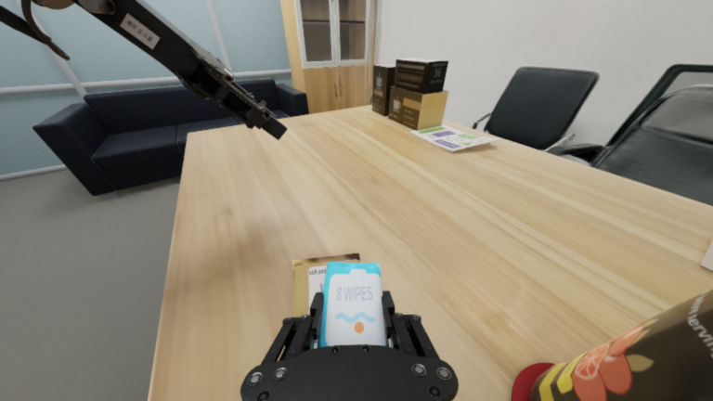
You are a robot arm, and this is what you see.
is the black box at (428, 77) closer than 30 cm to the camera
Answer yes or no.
no
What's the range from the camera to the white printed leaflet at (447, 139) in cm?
58.5 cm
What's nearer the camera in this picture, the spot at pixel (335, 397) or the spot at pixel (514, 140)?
the spot at pixel (335, 397)
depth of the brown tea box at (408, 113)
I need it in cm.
65.9 cm
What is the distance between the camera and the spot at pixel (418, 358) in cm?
10.0 cm
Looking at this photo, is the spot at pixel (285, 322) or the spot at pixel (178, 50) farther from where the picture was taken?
the spot at pixel (178, 50)
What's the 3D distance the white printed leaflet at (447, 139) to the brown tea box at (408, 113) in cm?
15.3 cm
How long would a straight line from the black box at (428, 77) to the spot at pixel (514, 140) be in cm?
107.3 cm
